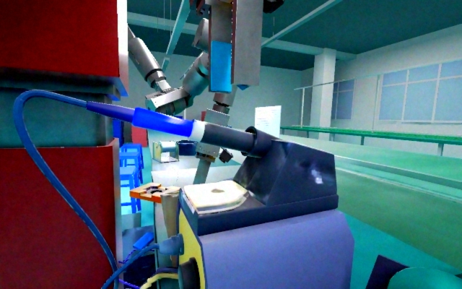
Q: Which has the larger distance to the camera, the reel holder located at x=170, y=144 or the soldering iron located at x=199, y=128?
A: the reel holder
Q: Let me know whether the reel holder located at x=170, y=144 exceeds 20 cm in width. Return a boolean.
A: false
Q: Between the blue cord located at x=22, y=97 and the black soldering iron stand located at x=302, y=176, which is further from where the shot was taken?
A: the black soldering iron stand
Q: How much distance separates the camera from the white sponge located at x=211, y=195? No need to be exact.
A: 20 cm
